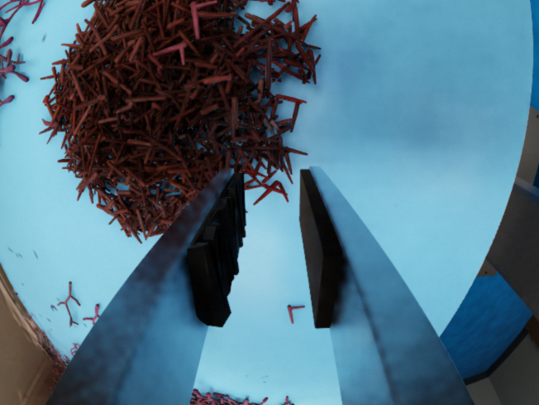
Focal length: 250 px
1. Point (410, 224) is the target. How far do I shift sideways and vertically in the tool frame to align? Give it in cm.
8.3 cm right, 3.4 cm down
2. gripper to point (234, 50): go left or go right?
left
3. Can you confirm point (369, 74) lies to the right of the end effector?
yep
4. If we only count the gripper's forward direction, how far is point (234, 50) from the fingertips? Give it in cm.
around 3.2 cm
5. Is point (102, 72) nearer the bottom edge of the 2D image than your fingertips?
nope
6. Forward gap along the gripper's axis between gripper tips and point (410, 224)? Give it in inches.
around 1.8 in
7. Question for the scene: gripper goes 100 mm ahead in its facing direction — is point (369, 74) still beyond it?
nope
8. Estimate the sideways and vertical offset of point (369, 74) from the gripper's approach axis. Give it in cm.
4.6 cm right, 4.8 cm up
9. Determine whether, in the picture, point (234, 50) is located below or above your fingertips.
above
